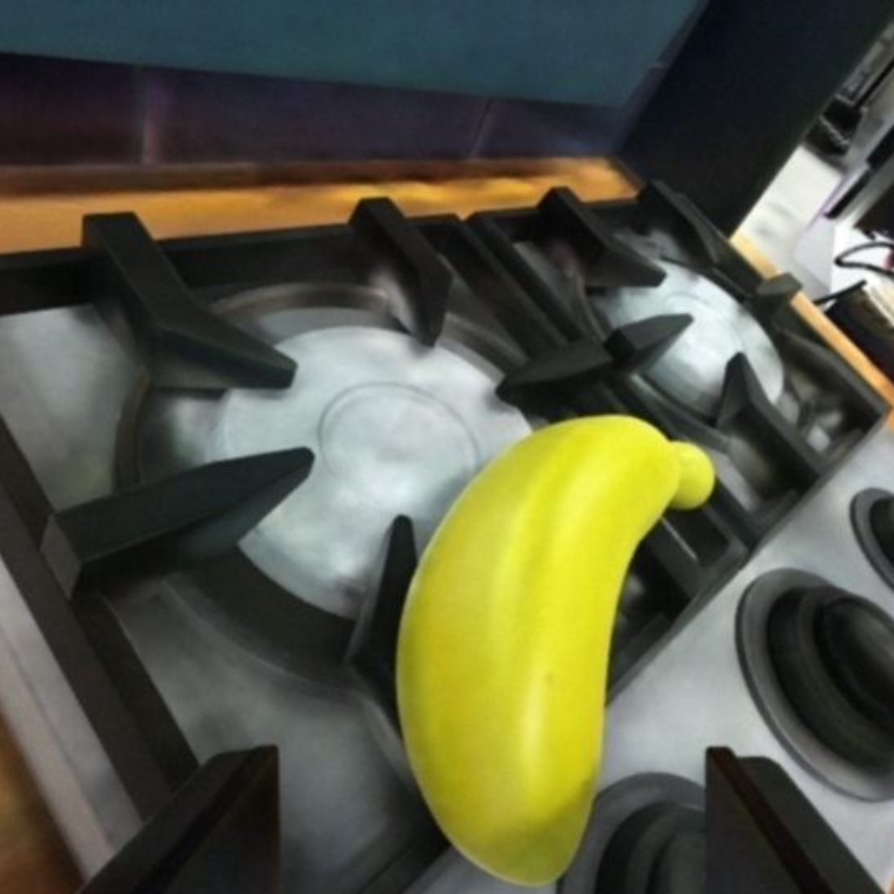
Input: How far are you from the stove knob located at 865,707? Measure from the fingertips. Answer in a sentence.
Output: The separation between the fingertips and the stove knob located at 865,707 measures 111 mm.
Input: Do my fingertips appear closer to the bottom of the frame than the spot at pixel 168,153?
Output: Yes.
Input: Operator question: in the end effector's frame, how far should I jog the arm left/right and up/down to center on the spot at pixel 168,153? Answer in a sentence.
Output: To line the gripper up with the spot at pixel 168,153 in its own frame, it should move 101 mm left and 134 mm up.
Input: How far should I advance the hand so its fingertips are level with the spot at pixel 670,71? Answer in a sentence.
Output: The axial distance from the jaws to the spot at pixel 670,71 is 242 mm.
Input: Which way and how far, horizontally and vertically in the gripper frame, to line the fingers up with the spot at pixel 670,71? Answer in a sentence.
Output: To center the spot at pixel 670,71 on the tool axis, the gripper moves 76 mm right and 236 mm up.
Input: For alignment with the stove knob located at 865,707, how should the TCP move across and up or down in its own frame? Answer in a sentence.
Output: In the gripper frame, pointing the fingers straight at the stove knob located at 865,707 calls for a shift of 82 mm right and 13 mm down.
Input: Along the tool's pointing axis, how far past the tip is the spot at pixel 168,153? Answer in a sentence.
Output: Counting only the direction the gripper points, the spot at pixel 168,153 is ahead of the jaw tips by 114 mm.
